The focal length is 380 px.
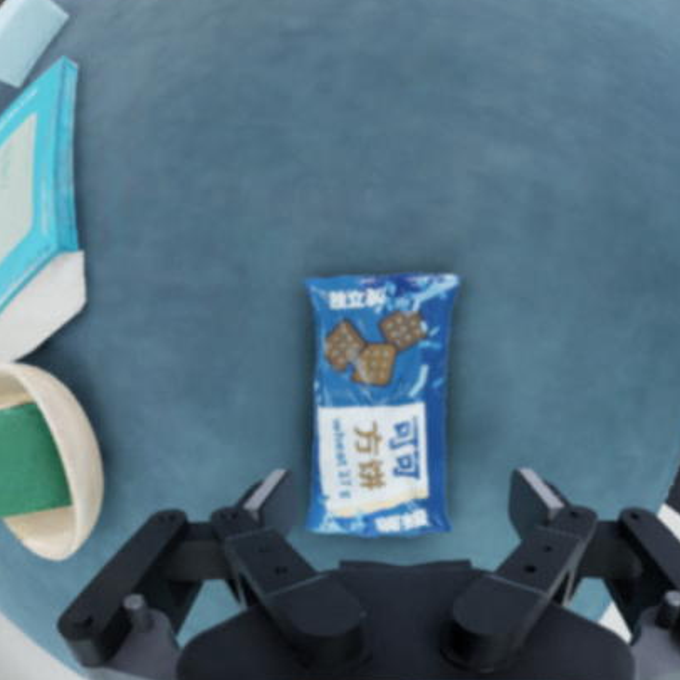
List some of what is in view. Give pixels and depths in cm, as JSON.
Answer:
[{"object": "wooden bowl", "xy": [22, 380], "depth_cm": 15.0}, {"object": "blue snack packet", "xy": [392, 334], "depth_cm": 14.6}]

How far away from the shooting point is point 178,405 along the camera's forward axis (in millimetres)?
180

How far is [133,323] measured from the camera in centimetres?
18.3

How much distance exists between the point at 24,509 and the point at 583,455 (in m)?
0.32

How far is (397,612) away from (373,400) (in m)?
0.09

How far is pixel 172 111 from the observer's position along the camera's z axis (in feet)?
0.58

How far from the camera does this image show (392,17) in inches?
6.16

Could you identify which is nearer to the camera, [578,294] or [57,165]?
[578,294]

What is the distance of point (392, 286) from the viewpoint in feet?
0.48

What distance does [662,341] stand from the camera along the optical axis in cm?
14.1

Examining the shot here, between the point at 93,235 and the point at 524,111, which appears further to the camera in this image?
the point at 93,235

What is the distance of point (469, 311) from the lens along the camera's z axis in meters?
0.16

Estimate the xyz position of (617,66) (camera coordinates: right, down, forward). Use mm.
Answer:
(148, -166, 137)

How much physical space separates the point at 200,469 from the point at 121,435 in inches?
2.14

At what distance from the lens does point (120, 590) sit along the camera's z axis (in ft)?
0.20

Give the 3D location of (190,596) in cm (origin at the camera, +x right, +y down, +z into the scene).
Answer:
(-4.6, 7.1, 8.6)

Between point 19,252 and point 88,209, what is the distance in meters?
0.05

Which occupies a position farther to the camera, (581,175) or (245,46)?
(245,46)
